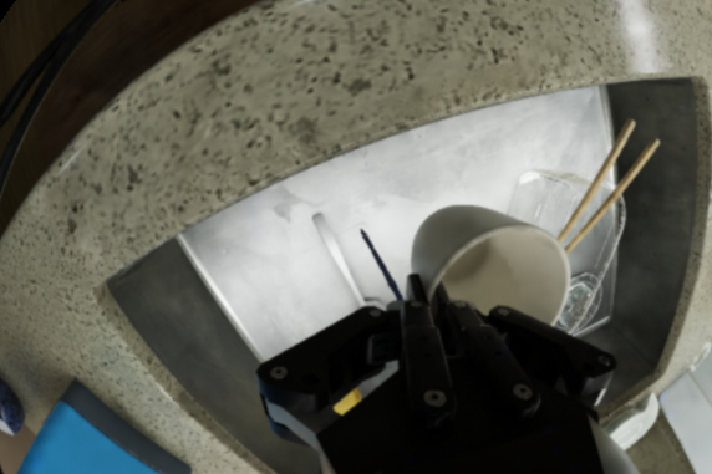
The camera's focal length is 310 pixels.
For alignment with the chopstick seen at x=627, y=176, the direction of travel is right.
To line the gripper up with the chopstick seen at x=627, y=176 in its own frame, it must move three inches up.
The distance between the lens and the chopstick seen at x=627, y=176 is eight inches.
